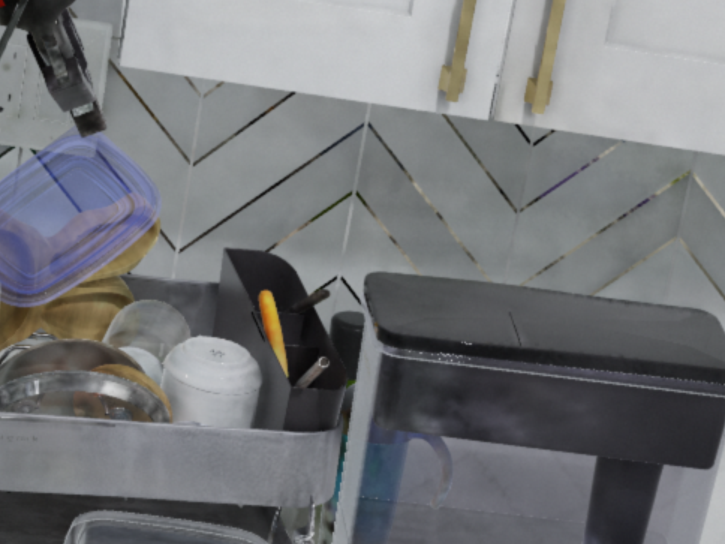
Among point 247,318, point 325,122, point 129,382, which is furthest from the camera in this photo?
point 325,122

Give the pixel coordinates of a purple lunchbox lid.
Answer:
(0, 242)

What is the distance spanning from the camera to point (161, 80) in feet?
9.834

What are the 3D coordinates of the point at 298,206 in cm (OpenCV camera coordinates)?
(-5.7, -5.9, 304.3)

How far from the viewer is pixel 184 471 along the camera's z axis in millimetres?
2641

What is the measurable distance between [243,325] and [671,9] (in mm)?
453

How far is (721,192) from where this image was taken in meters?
3.055

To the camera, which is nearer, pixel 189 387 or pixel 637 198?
pixel 189 387

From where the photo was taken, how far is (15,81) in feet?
9.787

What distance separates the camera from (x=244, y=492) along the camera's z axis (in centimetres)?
265.8

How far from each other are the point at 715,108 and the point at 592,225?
0.390m

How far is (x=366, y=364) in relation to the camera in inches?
102.84

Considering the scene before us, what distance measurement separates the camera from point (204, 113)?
301.0cm

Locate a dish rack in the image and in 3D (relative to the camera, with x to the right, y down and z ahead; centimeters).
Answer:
(39, 448), at (-24.7, 13.5, 260.7)

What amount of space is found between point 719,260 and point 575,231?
0.134 m

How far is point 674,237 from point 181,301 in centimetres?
45.9

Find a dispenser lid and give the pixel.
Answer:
(587, 328)

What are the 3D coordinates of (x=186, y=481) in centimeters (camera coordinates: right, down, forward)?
(-13.7, 16.3, 264.4)

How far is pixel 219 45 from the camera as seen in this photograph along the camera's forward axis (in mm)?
2650

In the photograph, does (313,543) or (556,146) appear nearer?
(313,543)
